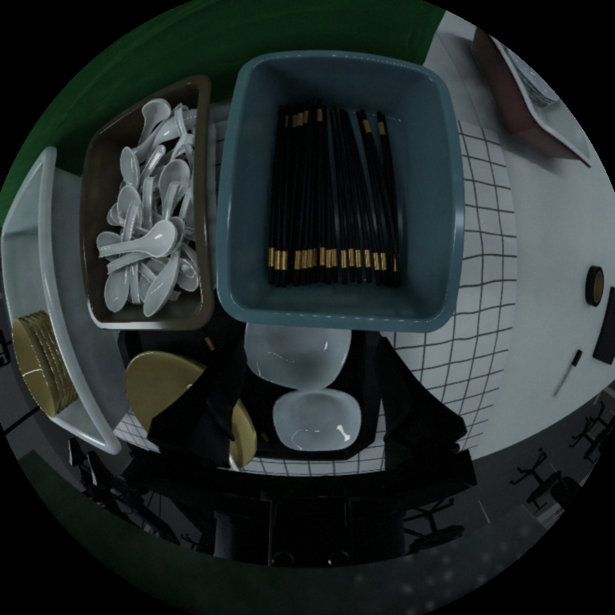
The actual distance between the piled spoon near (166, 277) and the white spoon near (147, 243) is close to 0.048 meters.
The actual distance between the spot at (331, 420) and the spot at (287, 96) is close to 0.456 meters.
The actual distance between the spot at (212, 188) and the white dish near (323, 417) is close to 0.353 meters.
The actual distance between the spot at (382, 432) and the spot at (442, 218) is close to 0.331 meters.
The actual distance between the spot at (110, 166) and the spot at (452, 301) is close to 0.487 meters.
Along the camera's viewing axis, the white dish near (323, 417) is 0.314 meters out.
